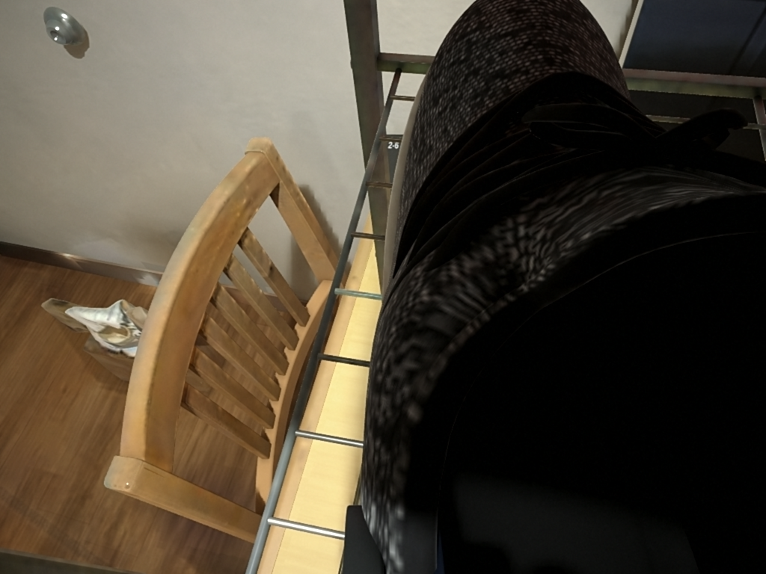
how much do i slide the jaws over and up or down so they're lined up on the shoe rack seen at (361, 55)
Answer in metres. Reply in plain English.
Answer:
Slide 0.014 m to the left and 0.110 m up.
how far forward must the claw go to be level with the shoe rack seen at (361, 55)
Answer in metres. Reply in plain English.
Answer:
That'd be 0.246 m.
